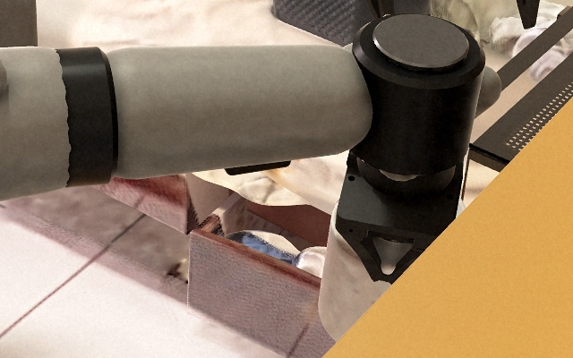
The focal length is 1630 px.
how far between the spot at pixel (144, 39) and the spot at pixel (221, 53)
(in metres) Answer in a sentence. Between the spot at pixel (144, 39) and the spot at pixel (221, 53), the distance is 1.55 m.
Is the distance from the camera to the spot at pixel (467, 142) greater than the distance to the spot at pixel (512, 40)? No.
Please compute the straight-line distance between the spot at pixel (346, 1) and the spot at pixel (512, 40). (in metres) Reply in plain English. Straight-line distance, the spot at pixel (346, 1) to the spot at pixel (512, 40): 0.23 m.
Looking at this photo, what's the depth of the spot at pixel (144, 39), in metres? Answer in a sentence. The spot at pixel (144, 39) is at a depth of 2.28 m.
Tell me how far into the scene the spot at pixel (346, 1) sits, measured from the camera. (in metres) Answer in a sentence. The spot at pixel (346, 1) is at a depth of 2.13 m.
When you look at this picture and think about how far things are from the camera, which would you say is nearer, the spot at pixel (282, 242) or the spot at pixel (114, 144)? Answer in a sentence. Measured from the camera, the closer of the spot at pixel (282, 242) and the spot at pixel (114, 144) is the spot at pixel (114, 144).
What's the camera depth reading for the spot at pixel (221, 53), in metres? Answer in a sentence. The spot at pixel (221, 53) is at a depth of 0.75 m.
